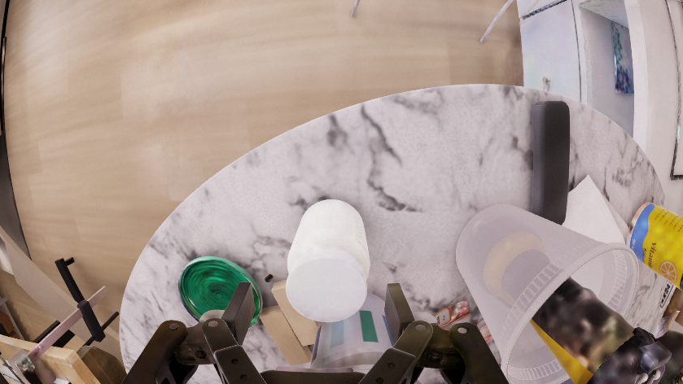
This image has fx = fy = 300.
Is the yellow container near (649, 226) leftwards compared to the claw? Return JSON.
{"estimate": false}
Is the arm lined up on the spot at pixel (256, 192), give or take 4 cm? Return JSON.
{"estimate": false}
tool tip to the spot at pixel (337, 328), distance please
(in cm) Return JSON.
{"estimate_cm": 6.6}
Compute the distance from the fingertips to the spot at pixel (432, 275). (in cm) Return JSON.
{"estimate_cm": 14.2}
Approach-axis distance from fingertips to the yellow container near (649, 226), please. (in cm) Return JSON.
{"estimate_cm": 4.2}
how far till the fingertips are even with the spot at pixel (256, 192)
(in cm) Return JSON.
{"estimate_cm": 8.7}
